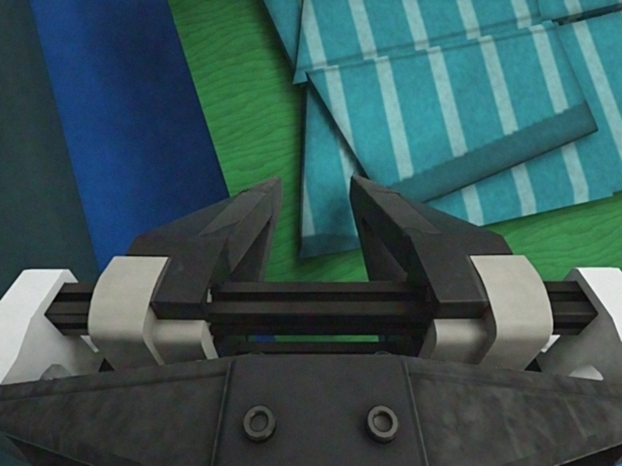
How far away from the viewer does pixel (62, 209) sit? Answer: ~25.2 centimetres.
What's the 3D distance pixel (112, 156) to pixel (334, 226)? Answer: ~21.1 centimetres.
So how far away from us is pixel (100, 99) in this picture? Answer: ~28.6 centimetres.
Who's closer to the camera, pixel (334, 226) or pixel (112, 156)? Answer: Pixel (334, 226).
